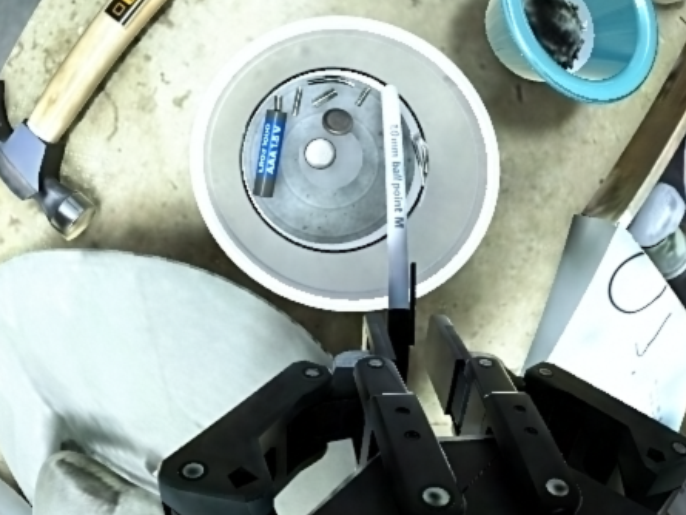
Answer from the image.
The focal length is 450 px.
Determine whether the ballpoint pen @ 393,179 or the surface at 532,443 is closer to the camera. the surface at 532,443
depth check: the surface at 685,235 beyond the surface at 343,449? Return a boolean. true
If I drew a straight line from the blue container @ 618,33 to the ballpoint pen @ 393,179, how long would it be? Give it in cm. roughly 13.7 centimetres
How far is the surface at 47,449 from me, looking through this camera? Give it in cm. roughly 24.7 centimetres
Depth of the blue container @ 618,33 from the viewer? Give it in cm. roughly 17.3 centimetres
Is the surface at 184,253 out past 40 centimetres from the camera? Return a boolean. false
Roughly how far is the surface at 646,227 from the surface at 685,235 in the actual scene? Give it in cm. roughly 4.0 centimetres
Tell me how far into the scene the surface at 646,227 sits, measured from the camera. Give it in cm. roughly 21.7 centimetres
